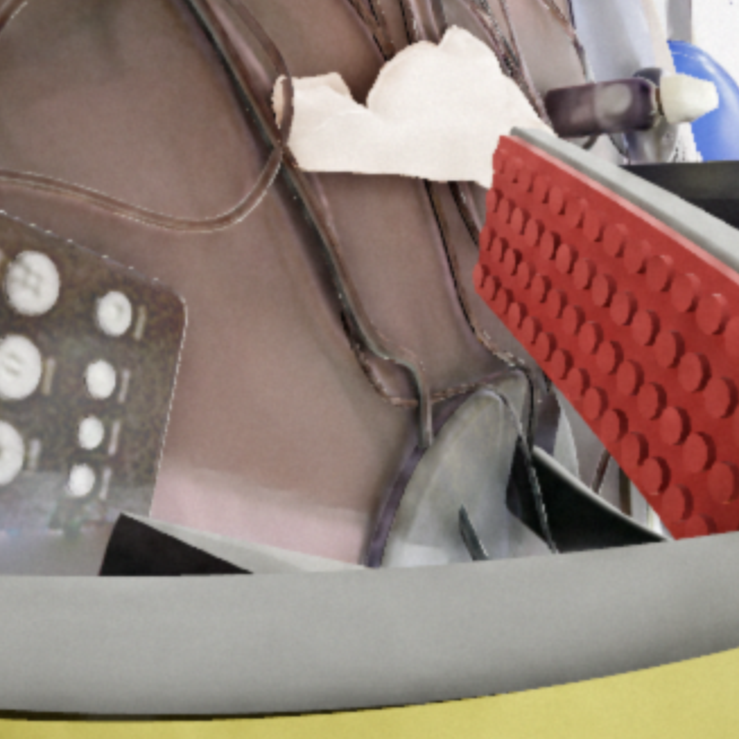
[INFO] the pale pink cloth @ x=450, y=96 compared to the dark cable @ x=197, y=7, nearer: The dark cable.
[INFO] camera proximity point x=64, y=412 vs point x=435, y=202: Point x=64, y=412.
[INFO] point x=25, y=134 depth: 206 mm.
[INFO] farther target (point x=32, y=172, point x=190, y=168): Point x=190, y=168.
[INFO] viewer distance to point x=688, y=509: 60 mm.
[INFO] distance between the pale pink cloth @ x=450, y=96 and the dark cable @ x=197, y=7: 136 mm.
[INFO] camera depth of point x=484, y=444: 394 mm.
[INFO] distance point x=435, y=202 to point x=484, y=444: 123 mm.
